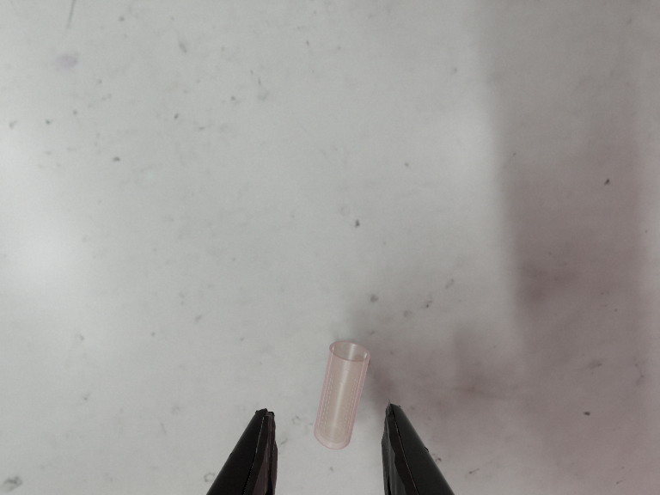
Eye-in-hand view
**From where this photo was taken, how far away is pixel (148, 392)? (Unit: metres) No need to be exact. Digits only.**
0.14

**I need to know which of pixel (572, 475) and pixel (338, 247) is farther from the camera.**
pixel (572, 475)

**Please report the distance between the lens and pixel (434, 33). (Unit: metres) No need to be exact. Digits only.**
0.13

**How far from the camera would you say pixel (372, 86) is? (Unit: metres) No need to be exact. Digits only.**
0.13

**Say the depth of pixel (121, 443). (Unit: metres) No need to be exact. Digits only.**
0.15

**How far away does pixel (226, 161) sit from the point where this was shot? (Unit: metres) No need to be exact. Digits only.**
0.13

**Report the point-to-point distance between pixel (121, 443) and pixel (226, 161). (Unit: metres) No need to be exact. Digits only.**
0.11

